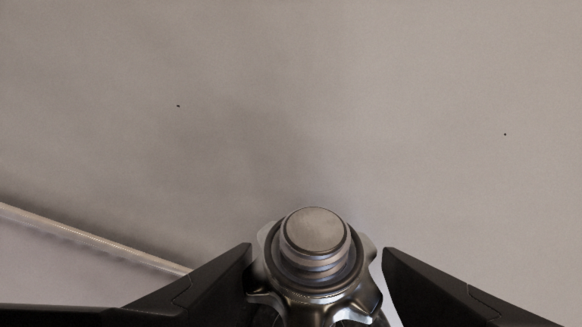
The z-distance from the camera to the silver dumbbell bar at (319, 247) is 3.0 inches.
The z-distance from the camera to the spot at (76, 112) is 4.6 inches.
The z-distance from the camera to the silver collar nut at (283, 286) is 3.0 inches.
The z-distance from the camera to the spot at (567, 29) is 4.6 inches.
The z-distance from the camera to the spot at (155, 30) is 4.1 inches.
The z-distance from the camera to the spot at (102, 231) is 5.8 inches.
